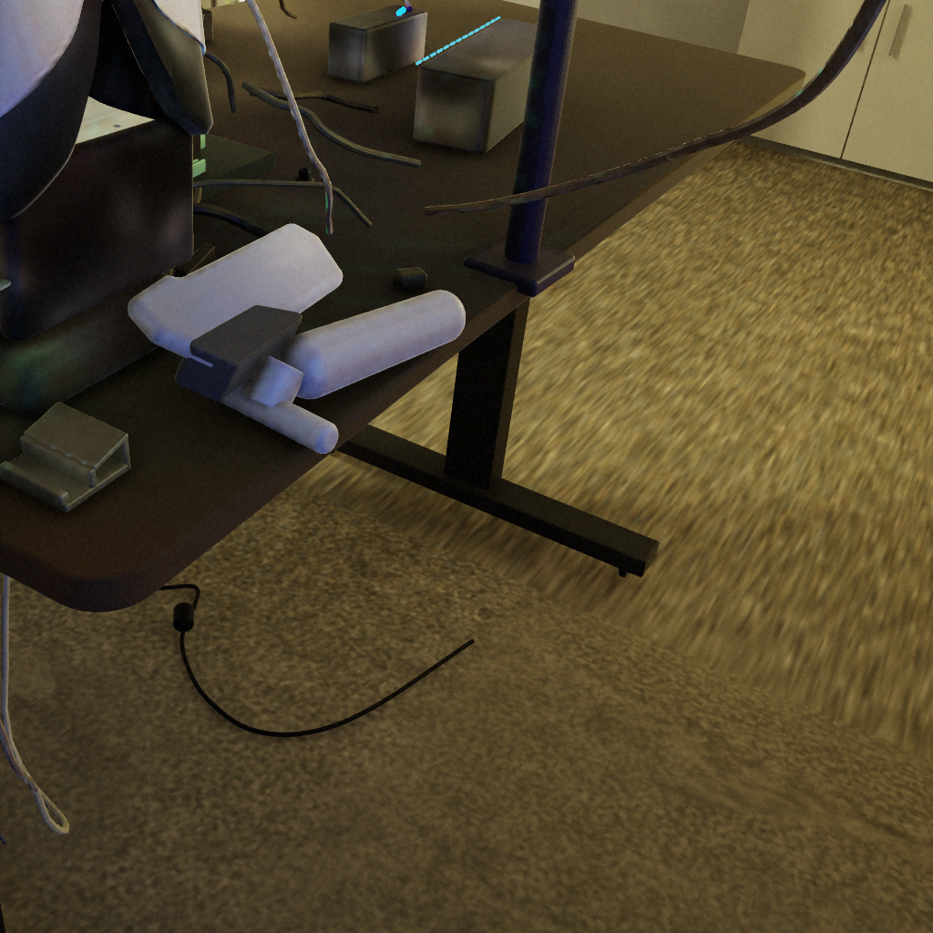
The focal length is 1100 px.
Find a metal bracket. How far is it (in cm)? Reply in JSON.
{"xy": [99, 456], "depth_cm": 48.2}
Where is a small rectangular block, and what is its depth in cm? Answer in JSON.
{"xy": [379, 33], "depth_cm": 105.4}
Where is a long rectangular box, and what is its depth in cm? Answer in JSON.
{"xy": [486, 96], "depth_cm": 89.5}
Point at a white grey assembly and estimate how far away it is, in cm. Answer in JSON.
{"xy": [208, 304], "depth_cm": 52.5}
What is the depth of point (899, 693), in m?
1.520
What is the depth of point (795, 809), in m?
1.331
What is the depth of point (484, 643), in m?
1.509
